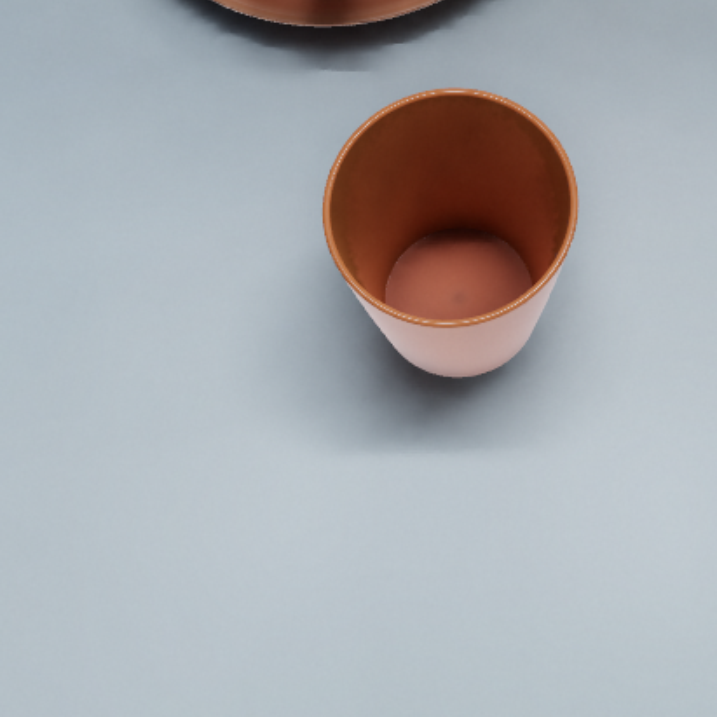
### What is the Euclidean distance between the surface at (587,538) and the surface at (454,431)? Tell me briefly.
Roughly 3.2 centimetres.

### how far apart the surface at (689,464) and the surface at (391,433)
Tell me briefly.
Best guess: 5.5 centimetres.

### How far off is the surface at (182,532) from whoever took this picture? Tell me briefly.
32.6 centimetres, roughly.

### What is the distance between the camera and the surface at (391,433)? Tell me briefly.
Its depth is about 32.8 centimetres.

